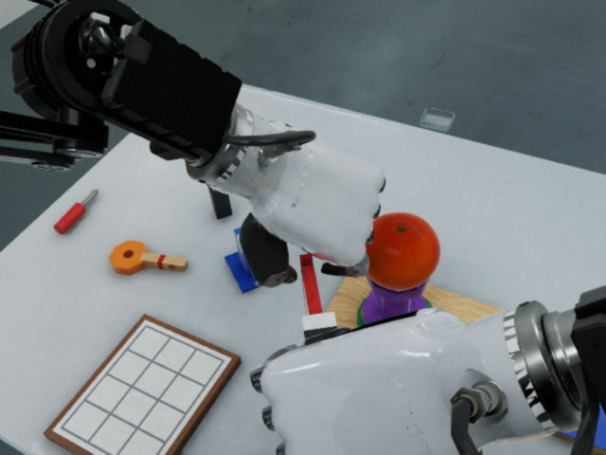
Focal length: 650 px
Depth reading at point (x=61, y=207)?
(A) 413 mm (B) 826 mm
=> B
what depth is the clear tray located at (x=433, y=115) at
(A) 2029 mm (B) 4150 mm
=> A
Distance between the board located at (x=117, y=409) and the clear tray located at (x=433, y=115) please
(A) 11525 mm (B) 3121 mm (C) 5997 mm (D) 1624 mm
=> D
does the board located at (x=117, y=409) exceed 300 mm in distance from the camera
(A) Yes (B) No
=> A
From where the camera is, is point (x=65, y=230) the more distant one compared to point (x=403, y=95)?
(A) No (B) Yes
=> A
